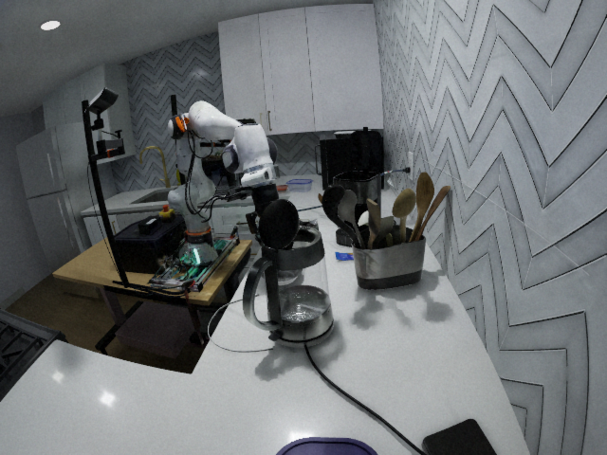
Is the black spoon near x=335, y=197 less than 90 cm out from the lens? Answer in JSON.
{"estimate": true}
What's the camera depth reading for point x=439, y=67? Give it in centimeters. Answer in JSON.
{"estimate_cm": 68.2}
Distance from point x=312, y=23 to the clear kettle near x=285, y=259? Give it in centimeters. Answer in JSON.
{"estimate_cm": 180.0}
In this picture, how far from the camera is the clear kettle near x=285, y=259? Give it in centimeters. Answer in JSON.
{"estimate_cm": 52.0}
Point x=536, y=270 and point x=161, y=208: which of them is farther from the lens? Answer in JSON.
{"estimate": "point x=161, y=208"}
